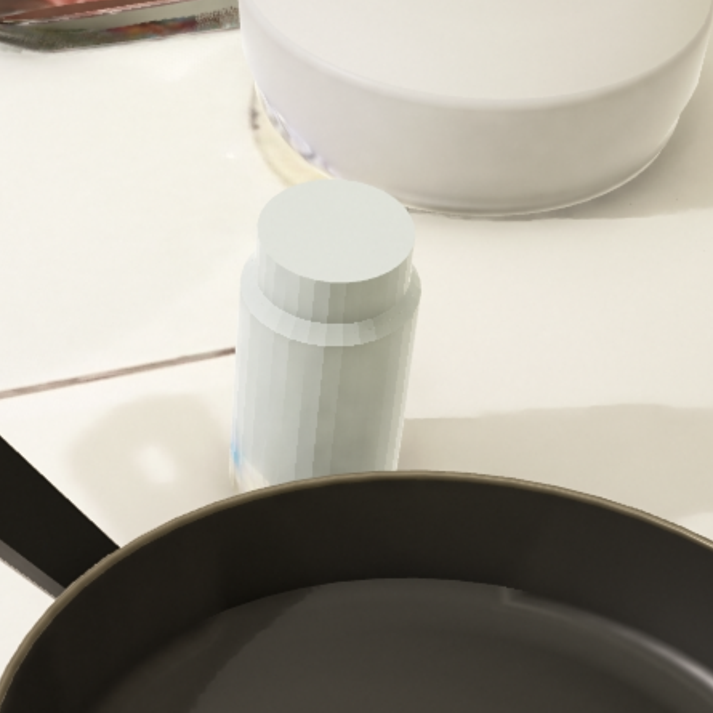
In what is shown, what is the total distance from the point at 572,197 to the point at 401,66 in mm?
79

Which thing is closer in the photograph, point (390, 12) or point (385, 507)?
point (385, 507)

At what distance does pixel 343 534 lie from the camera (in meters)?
0.65

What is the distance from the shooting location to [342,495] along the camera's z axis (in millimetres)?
644

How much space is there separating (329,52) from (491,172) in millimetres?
66

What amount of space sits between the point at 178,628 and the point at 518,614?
88 millimetres

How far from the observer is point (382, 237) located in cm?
66.8

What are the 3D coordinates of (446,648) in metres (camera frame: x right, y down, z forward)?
(0.023, 0.074, 0.638)

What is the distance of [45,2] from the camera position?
2.931 ft

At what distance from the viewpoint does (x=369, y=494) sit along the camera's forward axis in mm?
645

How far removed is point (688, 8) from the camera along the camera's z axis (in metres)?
0.84

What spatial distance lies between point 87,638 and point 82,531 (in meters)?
0.03

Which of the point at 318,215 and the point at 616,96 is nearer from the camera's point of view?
the point at 318,215

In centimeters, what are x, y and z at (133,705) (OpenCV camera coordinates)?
(-5.5, 8.6, 61.7)

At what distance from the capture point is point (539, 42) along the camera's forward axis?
2.662 ft

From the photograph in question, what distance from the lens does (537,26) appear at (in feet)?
2.67

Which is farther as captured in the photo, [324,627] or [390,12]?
[390,12]
